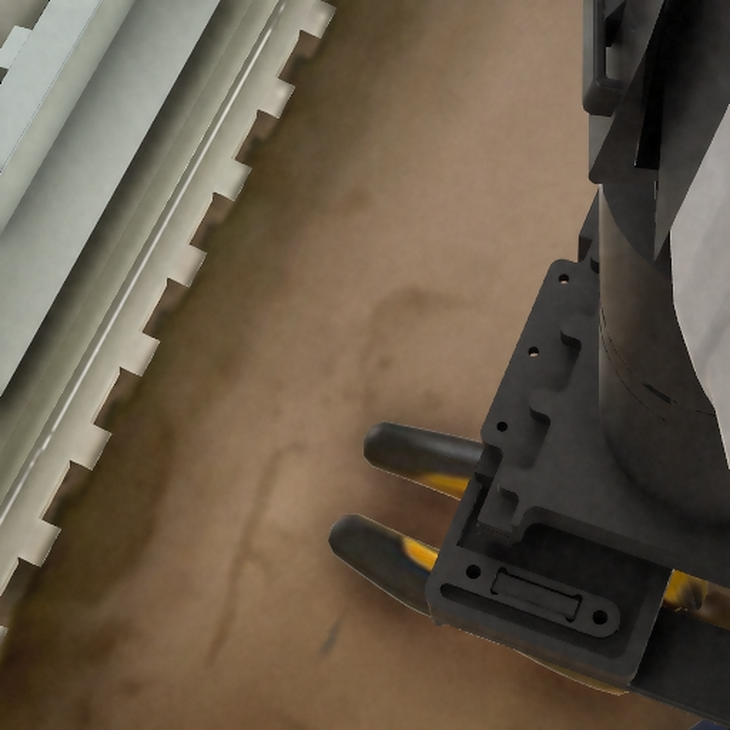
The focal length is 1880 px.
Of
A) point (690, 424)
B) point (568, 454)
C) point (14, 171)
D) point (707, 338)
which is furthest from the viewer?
point (14, 171)

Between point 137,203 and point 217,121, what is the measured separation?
1.45 inches

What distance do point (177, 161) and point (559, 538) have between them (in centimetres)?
19.3

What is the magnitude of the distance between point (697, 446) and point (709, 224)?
0.411 feet

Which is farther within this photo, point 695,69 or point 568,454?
point 568,454

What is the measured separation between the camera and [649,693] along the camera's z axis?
413 millimetres

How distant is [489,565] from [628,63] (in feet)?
0.564

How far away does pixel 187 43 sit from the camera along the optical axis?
1.854 feet

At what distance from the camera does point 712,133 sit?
0.254 metres

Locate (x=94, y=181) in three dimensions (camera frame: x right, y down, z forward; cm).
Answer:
(-7.9, -5.3, 54.7)

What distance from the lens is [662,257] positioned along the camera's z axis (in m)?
0.278

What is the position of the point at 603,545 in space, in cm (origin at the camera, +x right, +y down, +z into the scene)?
(5.4, 4.1, 42.4)

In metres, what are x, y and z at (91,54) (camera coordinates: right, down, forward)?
(-0.080, -0.091, 0.552)

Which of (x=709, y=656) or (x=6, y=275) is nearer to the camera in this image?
(x=709, y=656)

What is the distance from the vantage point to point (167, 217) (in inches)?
21.83

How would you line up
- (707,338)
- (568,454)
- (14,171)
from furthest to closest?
1. (14,171)
2. (568,454)
3. (707,338)

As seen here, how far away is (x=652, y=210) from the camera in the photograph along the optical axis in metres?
0.321

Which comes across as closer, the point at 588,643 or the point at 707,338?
the point at 707,338

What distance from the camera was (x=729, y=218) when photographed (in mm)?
244

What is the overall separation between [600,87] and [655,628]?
176mm

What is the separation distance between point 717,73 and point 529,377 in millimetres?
181

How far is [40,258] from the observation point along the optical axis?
53.7 centimetres

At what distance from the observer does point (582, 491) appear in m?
0.410
